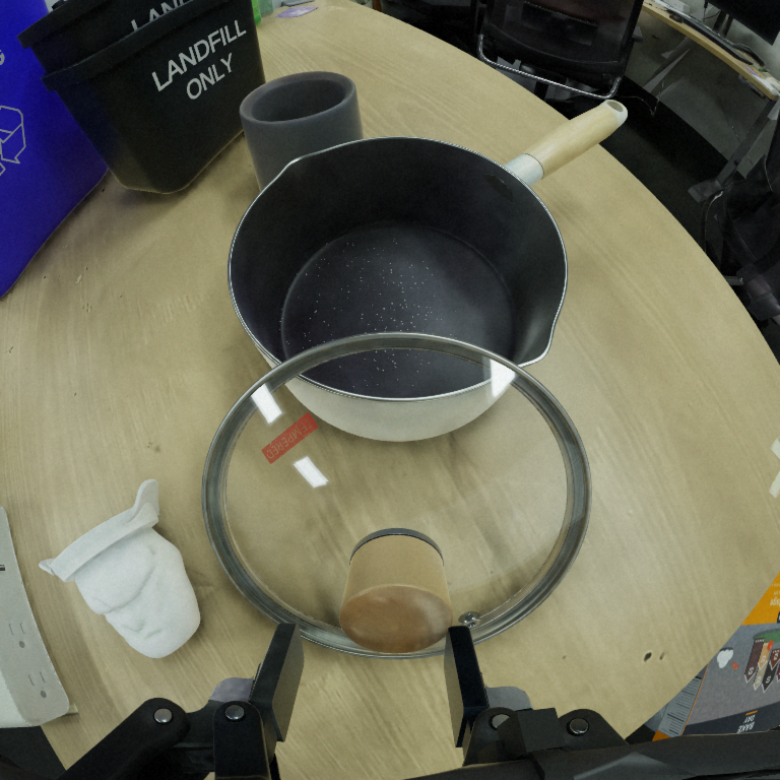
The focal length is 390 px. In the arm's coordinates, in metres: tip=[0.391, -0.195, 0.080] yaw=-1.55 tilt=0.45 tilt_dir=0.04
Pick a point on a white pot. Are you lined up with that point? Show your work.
White pot: pixel (370, 247)
Where the gripper would land: (373, 638)
Gap right in the image ≈ -0.008 m
Gap up in the image ≈ 0.222 m
Image right, in the arm's axes = (cos(yaw), sin(yaw)) = (cos(-1.55), sin(-1.55)) = (0.021, -1.000)
Image up, in the arm's axes = (-sin(yaw), cos(yaw)) = (1.000, 0.021)
Move = gap right * image right + gap up * image up = -0.008 * (0.021, -1.000) + 0.222 * (1.000, 0.021) = (0.222, 0.013) m
Goal = tip + move = (0.391, -0.195) + (0.222, 0.013) = (0.613, -0.182) m
Length of the move = sqrt(0.222^2 + 0.013^2) = 0.222 m
Lined up (within 0.02 m)? 0.222 >= 0.02, so no
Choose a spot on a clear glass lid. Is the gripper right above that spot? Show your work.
Clear glass lid: pixel (352, 493)
Where the gripper would land: (373, 638)
Gap right in the image ≈ -0.007 m
Gap up in the image ≈ 0.053 m
Image right, in the arm's axes = (cos(yaw), sin(yaw)) = (cos(-1.55), sin(-1.55)) = (0.021, -1.000)
Image up, in the arm's axes = (-sin(yaw), cos(yaw)) = (1.000, 0.021)
Move = gap right * image right + gap up * image up = -0.007 * (0.021, -1.000) + 0.053 * (1.000, 0.021) = (0.053, 0.008) m
Goal = tip + move = (0.391, -0.195) + (0.053, 0.008) = (0.444, -0.187) m
Length of the move = sqrt(0.053^2 + 0.008^2) = 0.054 m
Lined up (within 0.02 m)? 0.054 >= 0.02, so no
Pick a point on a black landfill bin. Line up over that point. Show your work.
Black landfill bin: pixel (154, 105)
Where the gripper would land: (373, 638)
Gap right in the image ≈ -0.170 m
Gap up in the image ≈ 0.312 m
Image right, in the arm's axes = (cos(yaw), sin(yaw)) = (cos(-1.55), sin(-1.55)) = (0.021, -1.000)
Image up, in the arm's axes = (-sin(yaw), cos(yaw)) = (1.000, 0.021)
Move = gap right * image right + gap up * image up = -0.170 * (0.021, -1.000) + 0.312 * (1.000, 0.021) = (0.308, 0.177) m
Goal = tip + move = (0.391, -0.195) + (0.308, 0.177) = (0.699, -0.018) m
Length of the move = sqrt(0.308^2 + 0.177^2) = 0.355 m
Already lined up (within 0.02 m)? 0.355 >= 0.02, so no
